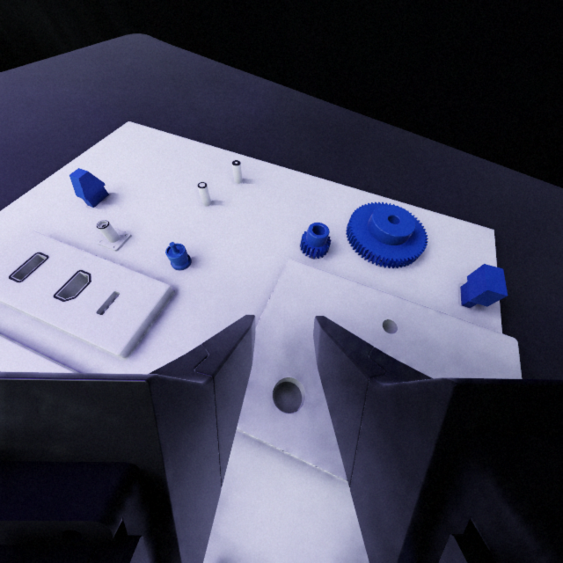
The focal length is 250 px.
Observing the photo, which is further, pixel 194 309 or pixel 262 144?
pixel 262 144

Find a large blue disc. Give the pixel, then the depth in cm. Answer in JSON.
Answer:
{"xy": [374, 229], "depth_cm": 18.5}

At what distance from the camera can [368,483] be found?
0.057 meters

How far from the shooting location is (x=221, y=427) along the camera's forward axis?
2.48 inches

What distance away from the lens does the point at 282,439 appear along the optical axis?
0.117 meters

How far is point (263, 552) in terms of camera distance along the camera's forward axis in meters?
0.107

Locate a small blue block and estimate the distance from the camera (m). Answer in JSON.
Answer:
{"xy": [96, 188], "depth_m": 0.198}

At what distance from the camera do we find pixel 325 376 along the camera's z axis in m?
0.087

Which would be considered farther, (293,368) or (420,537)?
(293,368)

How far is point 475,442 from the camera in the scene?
0.035 m

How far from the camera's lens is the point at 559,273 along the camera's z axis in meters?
0.203

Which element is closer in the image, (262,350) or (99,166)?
(262,350)

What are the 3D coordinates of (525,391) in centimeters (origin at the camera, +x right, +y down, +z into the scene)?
(3.3, 1.5, 3.3)

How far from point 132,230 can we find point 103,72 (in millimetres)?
316

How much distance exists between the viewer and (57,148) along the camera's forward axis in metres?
0.250

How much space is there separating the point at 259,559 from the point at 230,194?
0.231m

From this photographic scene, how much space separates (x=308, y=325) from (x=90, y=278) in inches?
5.69

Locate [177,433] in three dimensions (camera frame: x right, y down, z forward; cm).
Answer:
(-1.7, 2.5, 4.0)

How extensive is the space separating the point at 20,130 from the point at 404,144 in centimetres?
42.4
